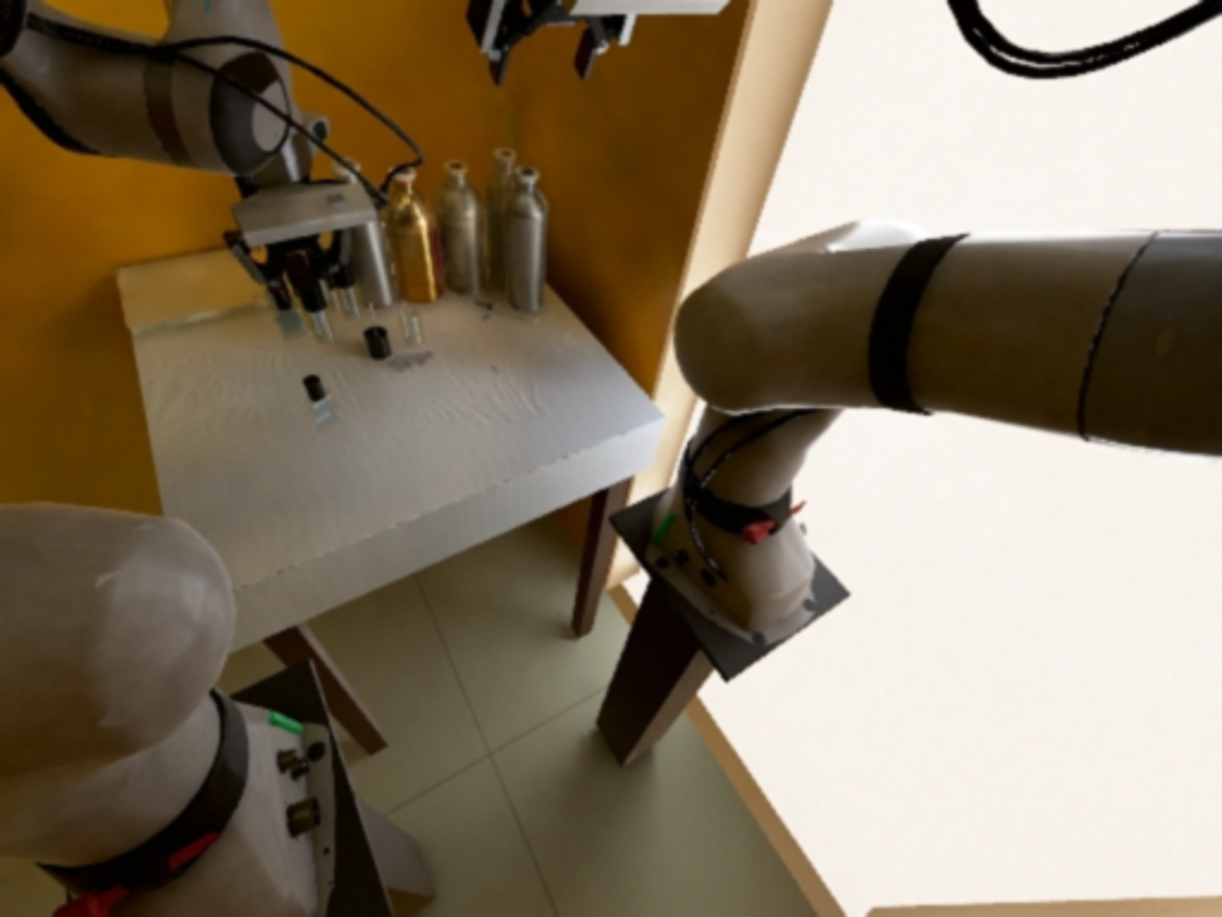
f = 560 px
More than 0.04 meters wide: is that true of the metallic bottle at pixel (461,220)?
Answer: Yep.
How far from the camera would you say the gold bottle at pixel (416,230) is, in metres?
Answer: 0.823 meters.
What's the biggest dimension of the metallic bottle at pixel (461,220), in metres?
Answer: 0.187 meters.
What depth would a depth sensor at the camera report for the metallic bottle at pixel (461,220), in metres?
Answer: 0.846 meters.
